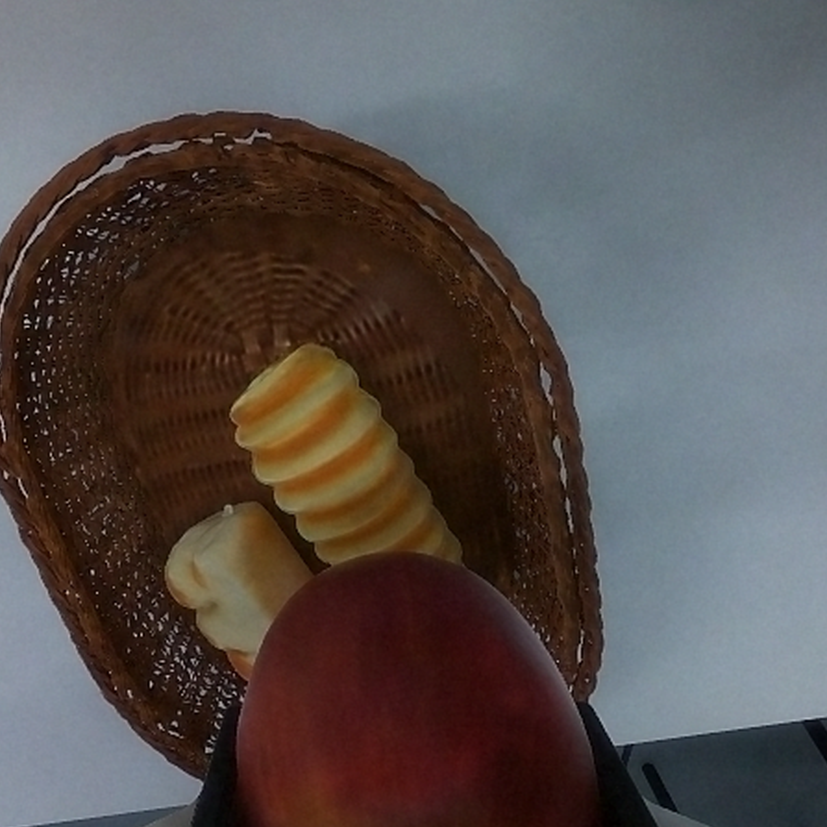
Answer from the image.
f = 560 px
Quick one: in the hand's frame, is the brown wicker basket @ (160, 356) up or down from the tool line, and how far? 0.065 m up.
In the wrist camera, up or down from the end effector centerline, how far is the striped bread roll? 0.014 m up.
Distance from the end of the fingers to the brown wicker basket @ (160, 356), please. 0.207 m.
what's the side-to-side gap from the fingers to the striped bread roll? 0.015 m to the left.
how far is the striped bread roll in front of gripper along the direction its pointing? 0.111 m.
